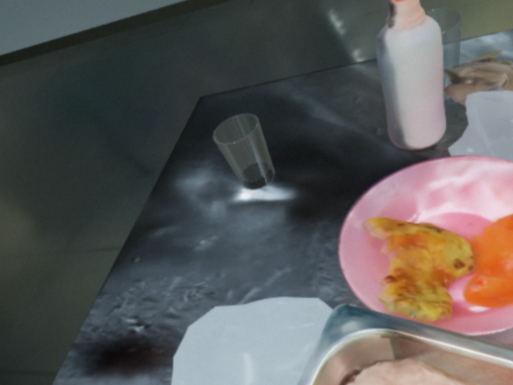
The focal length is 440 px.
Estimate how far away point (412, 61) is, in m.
0.49
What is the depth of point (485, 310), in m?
0.39
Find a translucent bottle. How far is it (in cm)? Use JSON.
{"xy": [419, 51], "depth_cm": 48.7}
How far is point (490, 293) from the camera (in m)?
0.41
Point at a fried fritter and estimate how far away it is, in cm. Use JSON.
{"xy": [444, 252], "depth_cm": 43.7}
